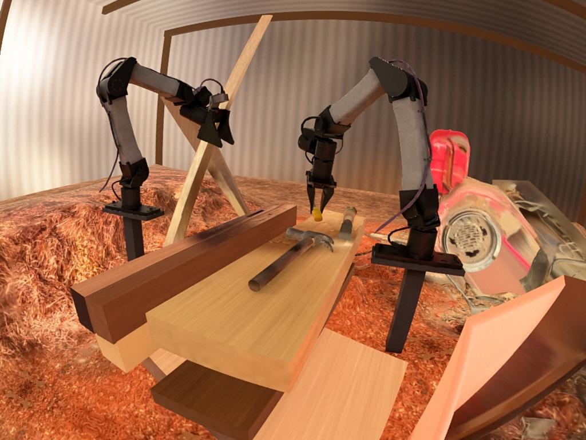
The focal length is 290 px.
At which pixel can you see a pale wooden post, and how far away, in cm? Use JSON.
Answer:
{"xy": [182, 222], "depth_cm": 108.7}

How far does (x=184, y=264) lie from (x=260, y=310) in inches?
10.30

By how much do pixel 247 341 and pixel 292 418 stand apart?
20.4 cm

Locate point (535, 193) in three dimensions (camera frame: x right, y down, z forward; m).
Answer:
(1.045, -0.115, 0.937)

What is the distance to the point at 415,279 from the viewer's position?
585 mm

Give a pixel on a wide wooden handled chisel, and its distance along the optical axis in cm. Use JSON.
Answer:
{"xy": [345, 226], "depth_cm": 79.0}

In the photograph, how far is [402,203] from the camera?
578 millimetres

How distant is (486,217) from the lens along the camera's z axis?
84.7cm

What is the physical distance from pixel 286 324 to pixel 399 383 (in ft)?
1.014

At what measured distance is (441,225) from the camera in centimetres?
96.7

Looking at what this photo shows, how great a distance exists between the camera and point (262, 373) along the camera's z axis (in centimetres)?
31.8

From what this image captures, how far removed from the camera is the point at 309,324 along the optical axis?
1.228 feet

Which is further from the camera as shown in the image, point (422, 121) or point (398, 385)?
point (422, 121)

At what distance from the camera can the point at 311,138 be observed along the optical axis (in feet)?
2.665

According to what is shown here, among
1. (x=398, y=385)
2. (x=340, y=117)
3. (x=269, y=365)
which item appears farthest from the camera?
(x=340, y=117)

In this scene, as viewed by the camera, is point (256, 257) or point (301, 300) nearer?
point (301, 300)

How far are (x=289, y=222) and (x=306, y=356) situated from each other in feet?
2.507

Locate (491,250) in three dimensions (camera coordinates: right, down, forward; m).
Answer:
(0.691, 0.106, 0.840)

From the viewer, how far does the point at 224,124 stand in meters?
0.942
